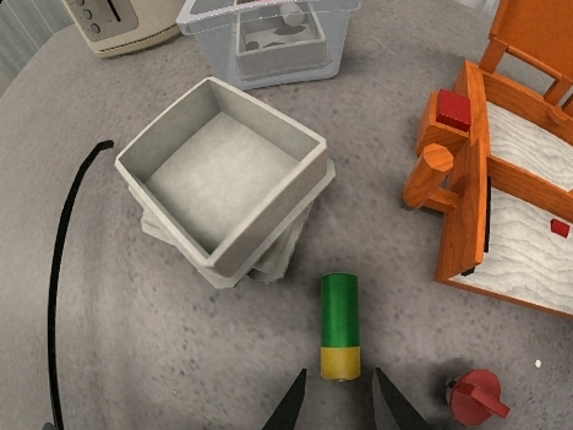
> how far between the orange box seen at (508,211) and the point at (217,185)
About 151 millimetres
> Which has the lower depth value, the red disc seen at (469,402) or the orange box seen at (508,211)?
The red disc
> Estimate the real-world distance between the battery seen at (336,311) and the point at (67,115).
About 316 millimetres
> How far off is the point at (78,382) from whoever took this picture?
About 118 millimetres
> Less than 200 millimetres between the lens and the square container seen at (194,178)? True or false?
True
